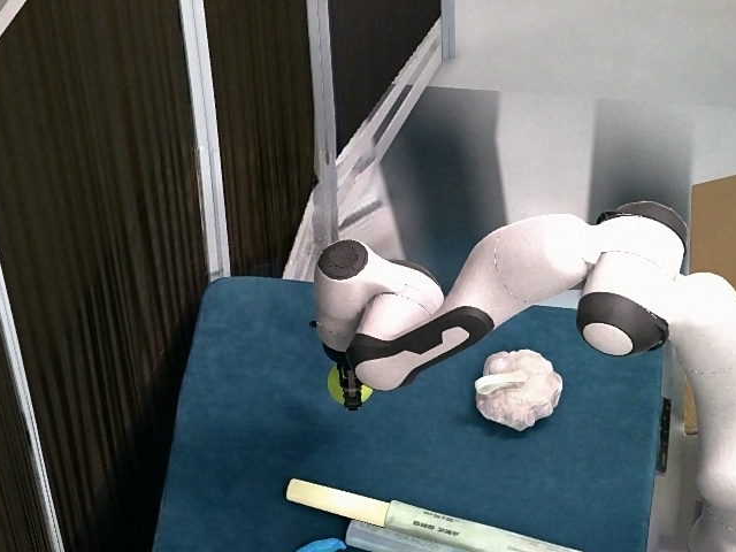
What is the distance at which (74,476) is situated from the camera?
460.0cm

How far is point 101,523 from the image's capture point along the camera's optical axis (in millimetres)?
4794

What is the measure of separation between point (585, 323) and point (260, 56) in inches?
41.20

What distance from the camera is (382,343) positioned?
415.8 centimetres

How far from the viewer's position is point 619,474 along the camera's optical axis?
14.859 ft

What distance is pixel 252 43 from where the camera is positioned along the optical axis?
4.706 meters

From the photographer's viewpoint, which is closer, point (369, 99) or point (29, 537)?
point (29, 537)

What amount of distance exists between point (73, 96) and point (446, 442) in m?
0.877

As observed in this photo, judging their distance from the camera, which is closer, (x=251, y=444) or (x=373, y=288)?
(x=373, y=288)

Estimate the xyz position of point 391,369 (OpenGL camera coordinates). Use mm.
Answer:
(32, -127, -4167)

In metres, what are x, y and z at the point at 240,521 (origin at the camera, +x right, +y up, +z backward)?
(-0.186, -0.360, -4.503)

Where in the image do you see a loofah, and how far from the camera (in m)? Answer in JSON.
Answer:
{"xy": [514, 388], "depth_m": 4.547}

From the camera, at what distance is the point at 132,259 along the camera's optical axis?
14.678ft

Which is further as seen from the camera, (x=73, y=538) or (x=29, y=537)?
(x=73, y=538)

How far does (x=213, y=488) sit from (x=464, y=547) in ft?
1.269

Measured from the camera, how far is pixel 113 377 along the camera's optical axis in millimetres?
4594

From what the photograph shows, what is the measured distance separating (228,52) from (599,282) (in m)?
0.863

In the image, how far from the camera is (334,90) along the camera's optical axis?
5289 millimetres
